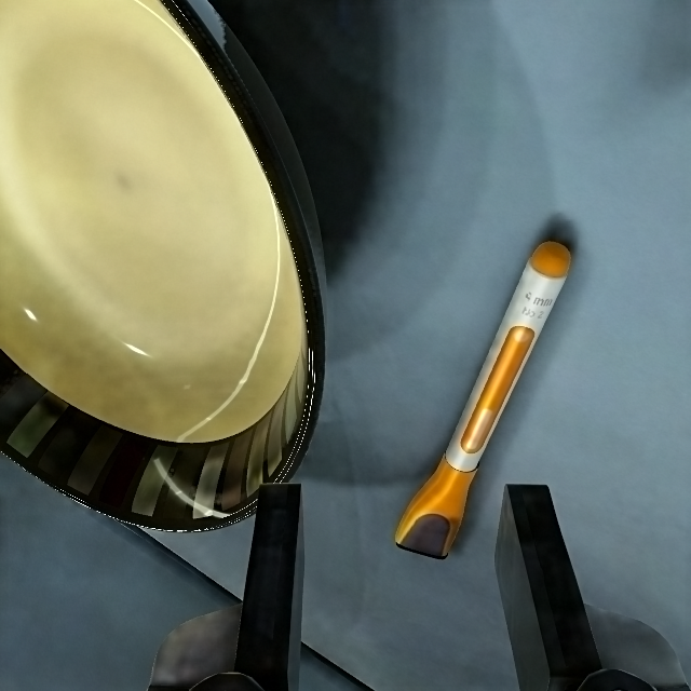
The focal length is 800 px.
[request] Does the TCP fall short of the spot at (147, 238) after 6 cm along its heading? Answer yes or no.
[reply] Yes.
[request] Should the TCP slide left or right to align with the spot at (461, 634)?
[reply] Right.
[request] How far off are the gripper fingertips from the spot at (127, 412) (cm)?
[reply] Approximately 16.4 cm.
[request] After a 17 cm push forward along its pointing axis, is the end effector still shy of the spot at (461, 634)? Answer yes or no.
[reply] No.
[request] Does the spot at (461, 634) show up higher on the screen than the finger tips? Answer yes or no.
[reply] No.
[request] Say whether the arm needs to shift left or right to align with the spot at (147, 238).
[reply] Left.
